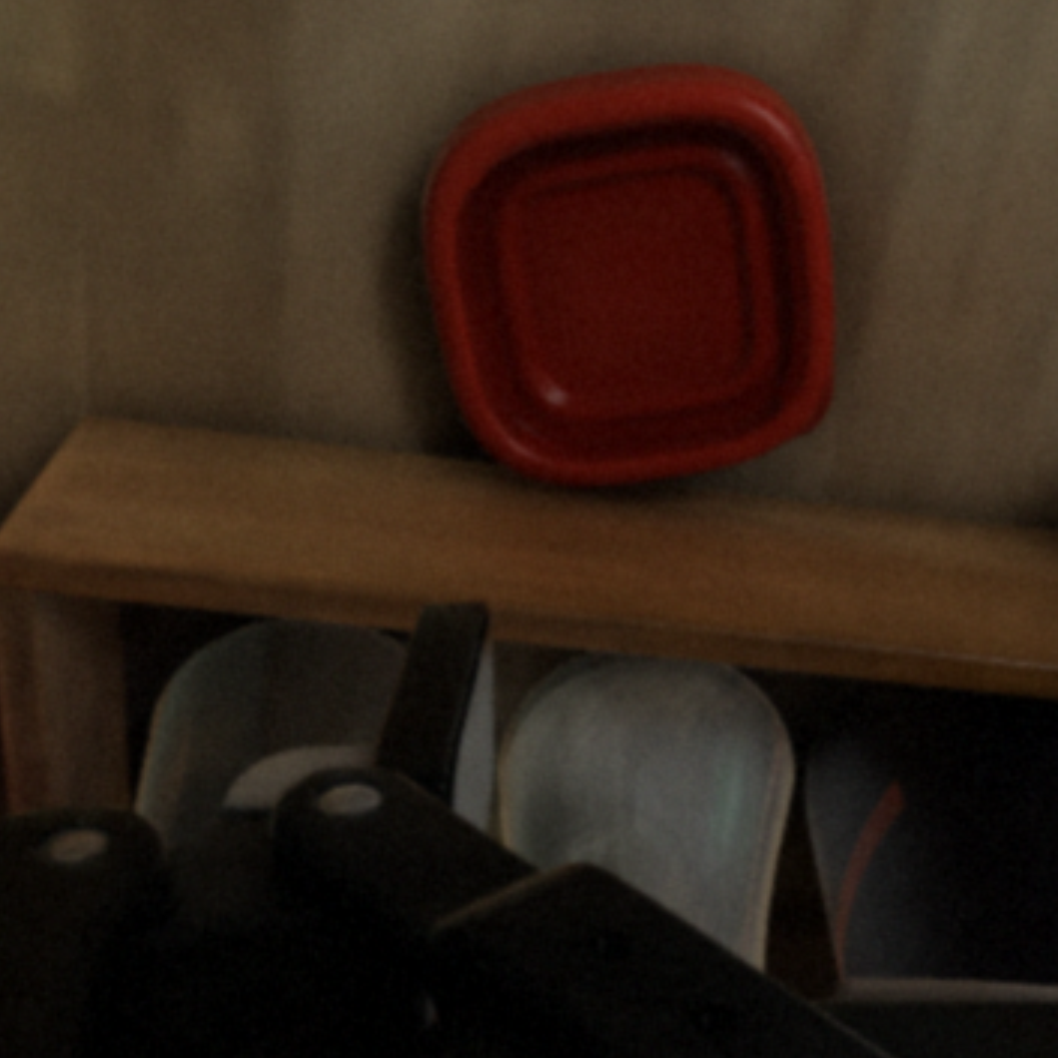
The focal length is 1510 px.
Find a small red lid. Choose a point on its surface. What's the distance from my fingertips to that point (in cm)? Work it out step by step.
Where the fingertips would meet: pixel (870, 652), depth ~ 17.3 cm
Small red lid: pixel (696, 298), depth ~ 25.6 cm
Forward = object depth - fingertip depth = 25.6 - 17.3 = 8.3 cm
Right of the fingertips ~ -1.8 cm
Down from the fingertips ~ -6.0 cm
Total distance = sqrt(forward**2 + right**2 + down**2) = sqrt(8.3**2 + (-1.8)**2 + (-6.0)**2) = 10.4 cm
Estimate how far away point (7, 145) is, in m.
0.244
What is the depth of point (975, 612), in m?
0.253
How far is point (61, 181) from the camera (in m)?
0.247
